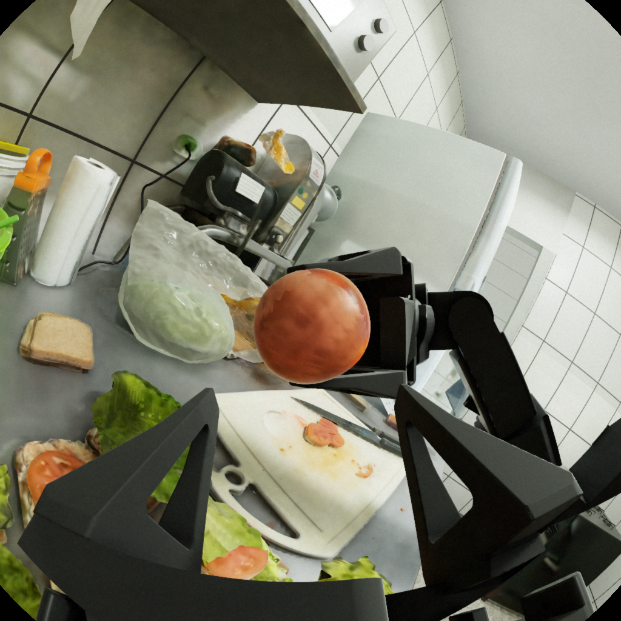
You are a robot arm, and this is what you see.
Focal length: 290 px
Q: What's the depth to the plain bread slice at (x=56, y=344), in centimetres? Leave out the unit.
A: 24.7
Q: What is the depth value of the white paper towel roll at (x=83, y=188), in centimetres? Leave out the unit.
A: 30.0
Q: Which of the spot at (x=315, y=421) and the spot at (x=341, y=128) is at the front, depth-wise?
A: spot at (x=315, y=421)
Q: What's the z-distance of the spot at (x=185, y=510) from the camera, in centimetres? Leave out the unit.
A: 7.5
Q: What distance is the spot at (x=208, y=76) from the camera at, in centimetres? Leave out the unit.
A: 52.2
